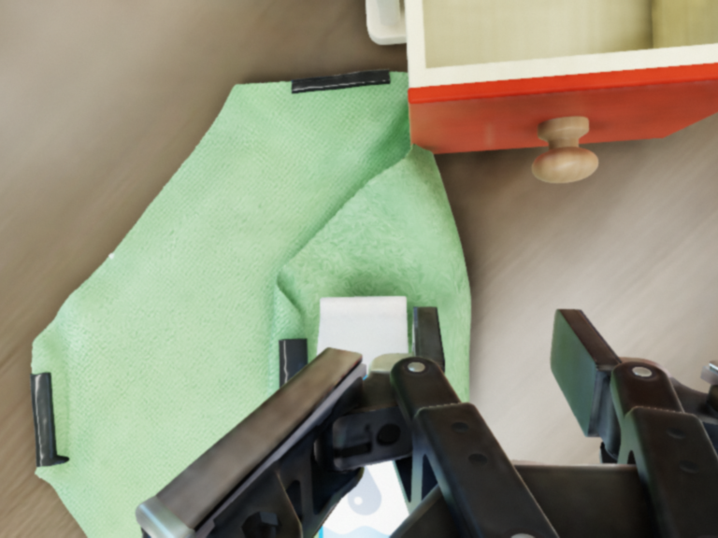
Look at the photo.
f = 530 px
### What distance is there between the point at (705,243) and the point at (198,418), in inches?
Roughly 10.1 in in a straight line.

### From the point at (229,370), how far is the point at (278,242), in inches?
I get 2.7 in.

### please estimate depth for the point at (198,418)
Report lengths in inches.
10.6 in, roughly.

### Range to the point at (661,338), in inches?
Its depth is about 9.6 in.

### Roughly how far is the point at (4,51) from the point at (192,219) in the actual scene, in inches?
Roughly 5.2 in.

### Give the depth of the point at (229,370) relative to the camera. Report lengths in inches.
That's 10.5 in.

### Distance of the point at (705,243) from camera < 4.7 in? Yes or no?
No

